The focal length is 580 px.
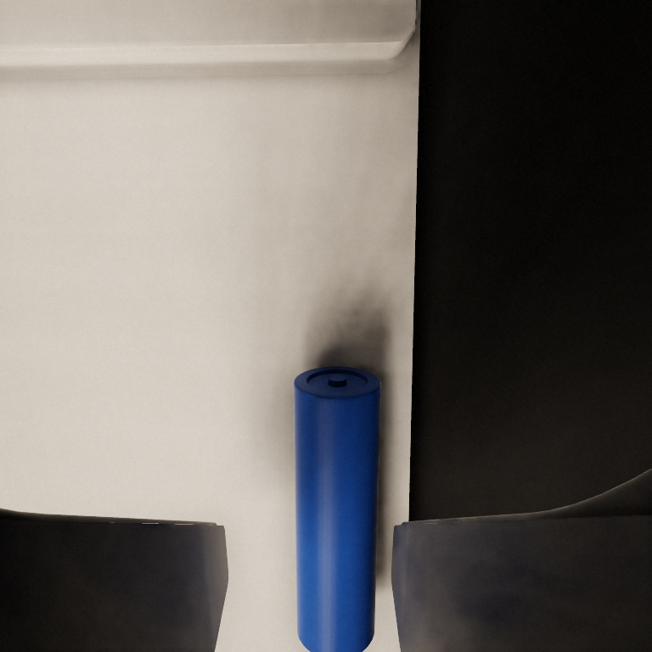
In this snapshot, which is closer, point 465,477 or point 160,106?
point 160,106

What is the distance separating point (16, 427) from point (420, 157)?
8.7 centimetres

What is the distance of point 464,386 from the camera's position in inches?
4.33

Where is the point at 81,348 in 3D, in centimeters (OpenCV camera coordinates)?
(-4.3, 0.4, 10.1)

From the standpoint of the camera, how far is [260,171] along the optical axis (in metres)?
0.094

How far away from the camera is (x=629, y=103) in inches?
3.81

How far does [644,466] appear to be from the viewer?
0.114 meters

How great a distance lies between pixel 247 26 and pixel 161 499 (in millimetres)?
82

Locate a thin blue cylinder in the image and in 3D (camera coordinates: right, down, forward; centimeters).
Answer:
(340, 556), at (0.2, 3.8, 9.6)

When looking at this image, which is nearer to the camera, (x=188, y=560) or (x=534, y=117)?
(x=188, y=560)

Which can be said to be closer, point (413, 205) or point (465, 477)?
point (413, 205)

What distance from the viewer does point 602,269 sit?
10.4 cm

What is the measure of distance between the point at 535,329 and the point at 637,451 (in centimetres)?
3.3

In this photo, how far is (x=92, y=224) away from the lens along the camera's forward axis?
0.096 meters

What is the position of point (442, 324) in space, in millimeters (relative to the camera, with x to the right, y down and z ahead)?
(22, 0, 107)

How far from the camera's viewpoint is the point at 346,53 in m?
0.082

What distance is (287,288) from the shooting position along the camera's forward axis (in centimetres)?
9.9
